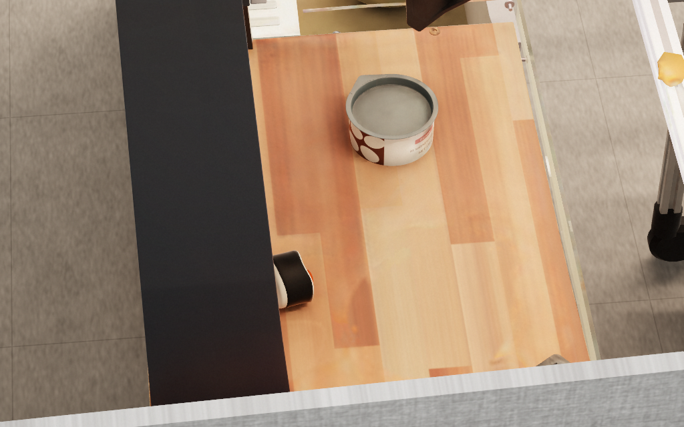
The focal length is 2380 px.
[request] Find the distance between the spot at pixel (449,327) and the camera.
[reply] 5.2 ft
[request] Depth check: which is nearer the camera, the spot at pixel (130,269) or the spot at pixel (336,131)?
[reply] the spot at pixel (336,131)
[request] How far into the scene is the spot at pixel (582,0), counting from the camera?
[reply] 8.4 ft
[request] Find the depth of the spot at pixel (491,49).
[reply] 5.8 ft
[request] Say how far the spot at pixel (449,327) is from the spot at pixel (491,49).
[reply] 0.9 ft
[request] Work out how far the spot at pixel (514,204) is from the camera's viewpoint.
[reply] 5.4 ft
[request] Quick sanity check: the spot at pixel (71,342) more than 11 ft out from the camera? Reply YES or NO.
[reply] NO
